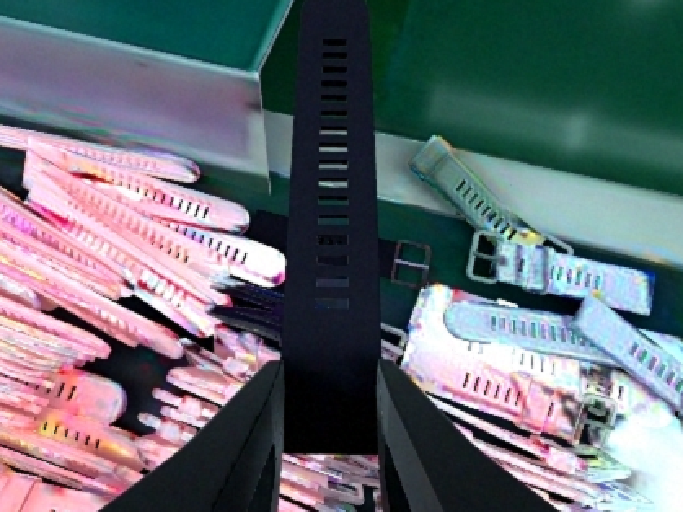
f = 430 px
From the pale pink straps at 432,349 to the point at 13,498 it is 17.1 centimeters.
The actual distance between the blue-grey strap at 457,318 and the point at 38,196 is close to 21.6 centimeters.
Of the pale pink straps at 432,349 and the long black strap at 318,411, the one sitting further away is the pale pink straps.
The point at 251,116 sits 18.4 centimeters from the camera.
In camera coordinates, the point at 250,38 has a depth of 16.6 centimeters.
Of the point at 543,108 and the long pink strap at 46,204, nearest the camera position is the long pink strap at 46,204.
Relative to the camera, the point at 38,196 sits at a depth of 21.0 centimeters.
